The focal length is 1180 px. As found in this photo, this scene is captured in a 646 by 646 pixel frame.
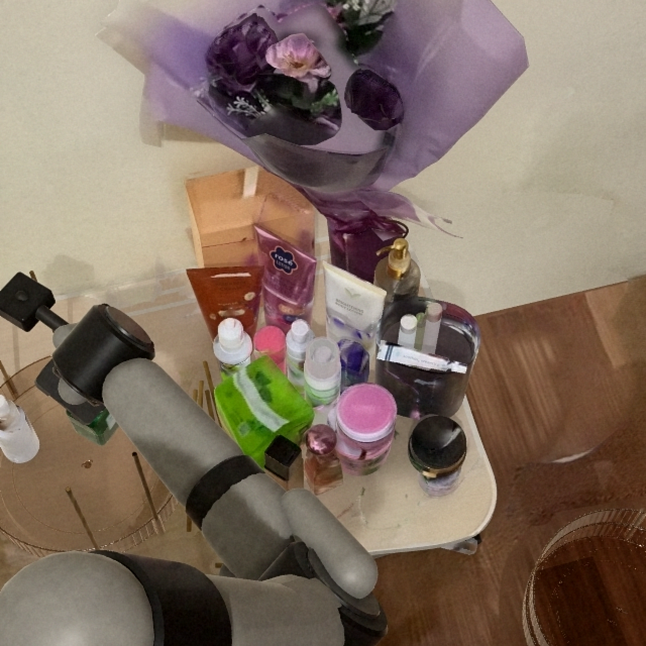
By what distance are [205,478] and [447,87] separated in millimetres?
447

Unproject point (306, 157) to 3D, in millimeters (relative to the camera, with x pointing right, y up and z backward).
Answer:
(-16, 157, -1122)

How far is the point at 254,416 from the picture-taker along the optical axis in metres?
1.27

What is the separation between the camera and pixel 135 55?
1.12 metres

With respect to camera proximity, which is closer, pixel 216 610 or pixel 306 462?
pixel 216 610

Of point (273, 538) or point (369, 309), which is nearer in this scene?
point (273, 538)

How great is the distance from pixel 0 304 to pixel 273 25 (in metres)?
0.37

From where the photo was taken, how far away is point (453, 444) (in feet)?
4.21

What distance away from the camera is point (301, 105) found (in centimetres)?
112.0

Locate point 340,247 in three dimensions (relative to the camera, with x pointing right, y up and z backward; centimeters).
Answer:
(2.0, 8.4, -132.6)

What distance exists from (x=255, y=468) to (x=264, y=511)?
0.04 meters

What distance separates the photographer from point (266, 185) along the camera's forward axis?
1309 millimetres

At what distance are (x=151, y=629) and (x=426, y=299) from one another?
2.585ft

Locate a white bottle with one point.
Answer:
(22, 442)

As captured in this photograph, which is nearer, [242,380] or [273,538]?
[273,538]

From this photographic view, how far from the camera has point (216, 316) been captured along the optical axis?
4.327ft

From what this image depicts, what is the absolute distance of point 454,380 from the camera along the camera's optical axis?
1272 mm

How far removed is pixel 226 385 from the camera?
1296 millimetres
